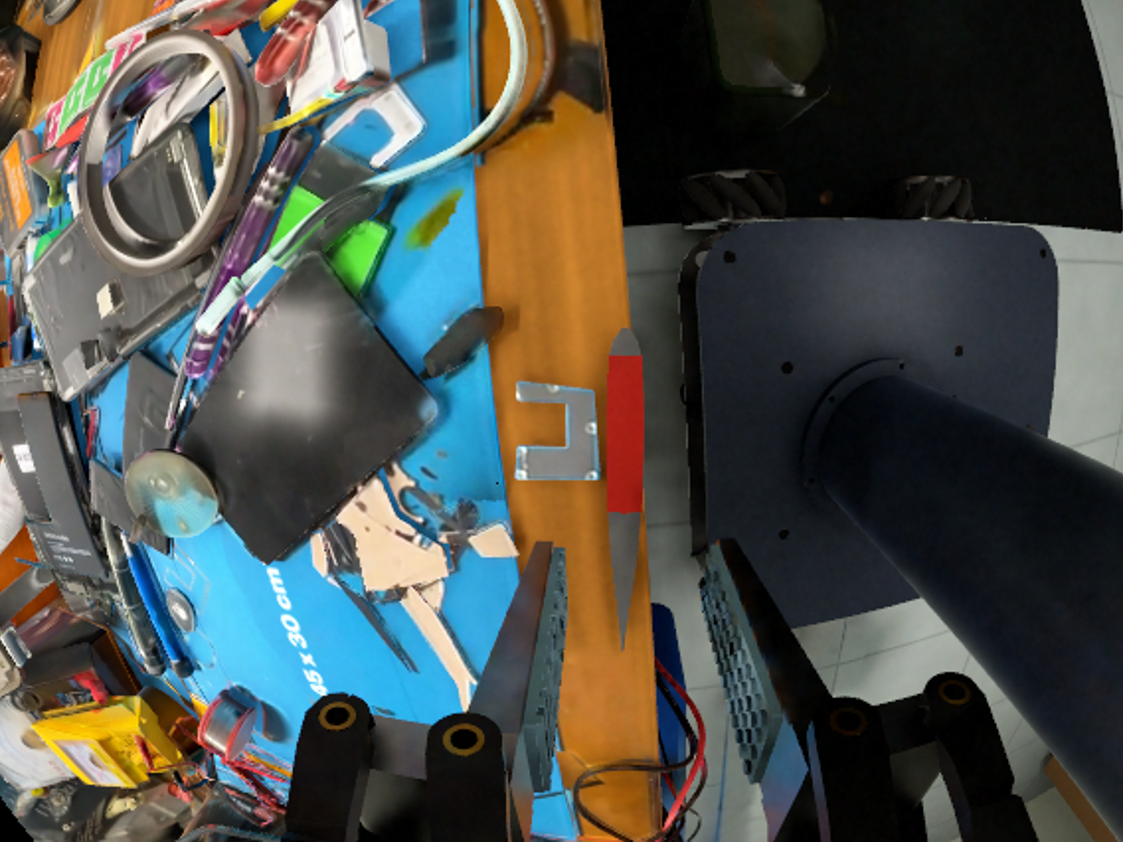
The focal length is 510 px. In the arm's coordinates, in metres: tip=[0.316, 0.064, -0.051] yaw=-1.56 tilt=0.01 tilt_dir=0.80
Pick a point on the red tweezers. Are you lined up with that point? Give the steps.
Red tweezers: pixel (631, 439)
Spot straight below the gripper: (631, 531)
Offset right in the image ≈ 0.000 m
Offset up in the image ≈ 0.030 m
Image right, in the arm's axes = (cos(yaw), sin(yaw)) = (cos(-1.56), sin(-1.56)) = (0.011, -1.000)
Image up, in the arm's axes = (-sin(yaw), cos(yaw)) = (1.000, 0.011)
Move = offset right * image right + offset up * image up = 0.000 * (0.011, -1.000) + 0.030 * (1.000, 0.011) = (0.030, 0.000) m
New position = tip + move = (0.316, 0.064) + (0.030, 0.000) = (0.346, 0.064) m
Distance to move = sqrt(0.030^2 + 0.000^2) = 0.030 m
Lined up (within 0.02 m)? 0.030 >= 0.02, so no
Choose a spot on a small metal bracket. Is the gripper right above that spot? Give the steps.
Small metal bracket: pixel (534, 461)
Spot straight below the gripper: (631, 531)
Offset right in the image ≈ -0.030 m
Offset up in the image ≈ 0.021 m
Image right, in the arm's axes = (cos(yaw), sin(yaw)) = (cos(-1.56), sin(-1.56)) = (0.011, -1.000)
Image up, in the arm's axes = (-sin(yaw), cos(yaw)) = (1.000, 0.011)
Move = offset right * image right + offset up * image up = -0.030 * (0.011, -1.000) + 0.021 * (1.000, 0.011) = (0.021, 0.030) m
New position = tip + move = (0.316, 0.064) + (0.021, 0.030) = (0.337, 0.094) m
Distance to move = sqrt(0.021^2 + 0.030^2) = 0.037 m
Lined up (within 0.02 m)? 0.037 >= 0.02, so no
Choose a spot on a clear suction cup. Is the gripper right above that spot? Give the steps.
Clear suction cup: pixel (186, 503)
Spot straight below the gripper: (631, 531)
Offset right in the image ≈ -0.171 m
Offset up in the image ≈ 0.000 m
Image right, in the arm's axes = (cos(yaw), sin(yaw)) = (cos(-1.56), sin(-1.56)) = (0.011, -1.000)
Image up, in the arm's axes = (-sin(yaw), cos(yaw)) = (1.000, 0.011)
Move = offset right * image right + offset up * image up = -0.171 * (0.011, -1.000) + 0.000 * (1.000, 0.011) = (-0.002, 0.171) m
New position = tip + move = (0.316, 0.064) + (-0.002, 0.171) = (0.314, 0.235) m
Distance to move = sqrt((-0.002)^2 + 0.171^2) = 0.171 m
Lined up (within 0.02 m)? 0.171 >= 0.02, so no
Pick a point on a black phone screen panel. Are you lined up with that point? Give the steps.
Black phone screen panel: pixel (254, 429)
Spot straight below the gripper: (631, 531)
Offset right in the image ≈ -0.132 m
Offset up in the image ≈ 0.030 m
Image right, in the arm's axes = (cos(yaw), sin(yaw)) = (cos(-1.56), sin(-1.56)) = (0.011, -1.000)
Image up, in the arm's axes = (-sin(yaw), cos(yaw)) = (1.000, 0.011)
Move = offset right * image right + offset up * image up = -0.132 * (0.011, -1.000) + 0.030 * (1.000, 0.011) = (0.029, 0.132) m
New position = tip + move = (0.316, 0.064) + (0.029, 0.132) = (0.345, 0.196) m
Distance to move = sqrt(0.029^2 + 0.132^2) = 0.135 m
Lined up (within 0.02 m)? 0.135 >= 0.02, so no
